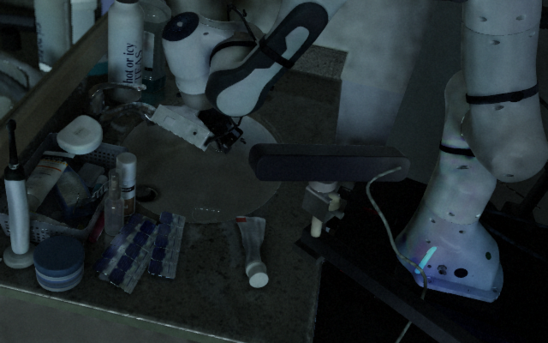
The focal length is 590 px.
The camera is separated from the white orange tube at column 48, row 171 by 40.5 in.
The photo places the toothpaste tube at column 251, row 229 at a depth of 41.7 in.
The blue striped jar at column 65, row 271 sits 34.4 in from the camera.
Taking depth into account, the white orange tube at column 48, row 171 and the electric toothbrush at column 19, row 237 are 6.4 in apart.
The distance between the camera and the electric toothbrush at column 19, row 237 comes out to 35.5 in.
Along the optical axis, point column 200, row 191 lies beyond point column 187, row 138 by 10.1 in.
